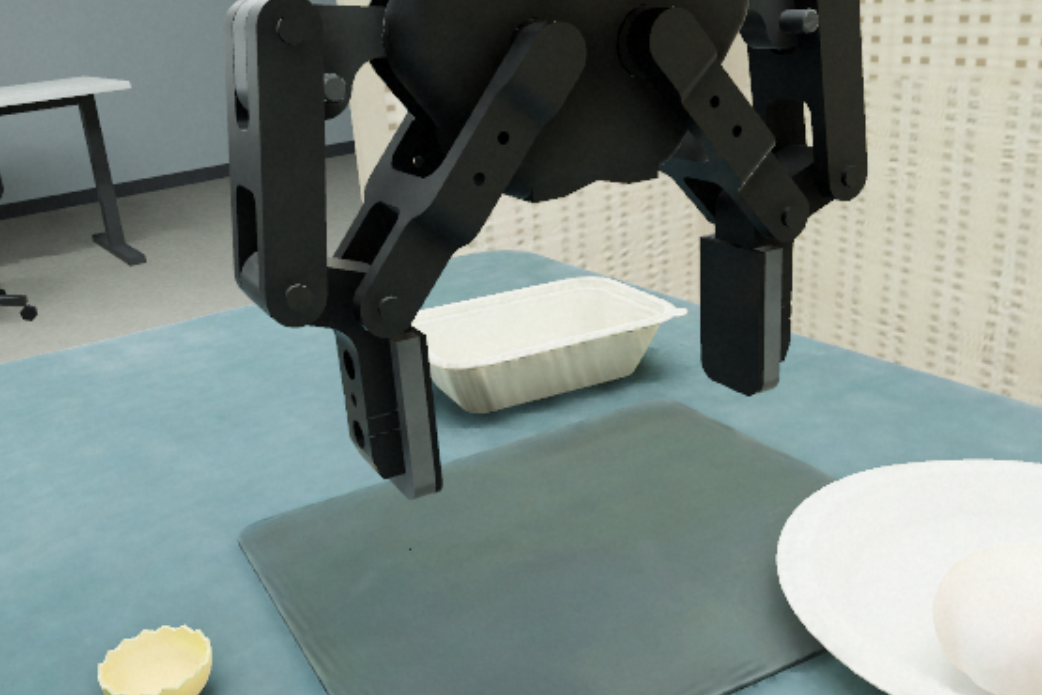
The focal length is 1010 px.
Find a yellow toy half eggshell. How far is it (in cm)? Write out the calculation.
Position in the image: (132, 679)
Opposite edges: (99, 683), (211, 660)
Size in pixels = √((211 − 99)² + (683 − 660)²) = 114 px
Real size ≈ 4.7 cm
Distance = focal length × real size ÷ size in pixels = 1010 × 4.7 ÷ 114 = 41.6 cm
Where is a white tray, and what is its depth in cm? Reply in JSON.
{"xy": [490, 335], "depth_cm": 75.2}
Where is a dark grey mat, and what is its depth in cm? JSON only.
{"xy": [468, 662], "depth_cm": 43.0}
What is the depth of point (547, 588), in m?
0.475
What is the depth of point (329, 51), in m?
0.187
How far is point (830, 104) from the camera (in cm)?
23.0
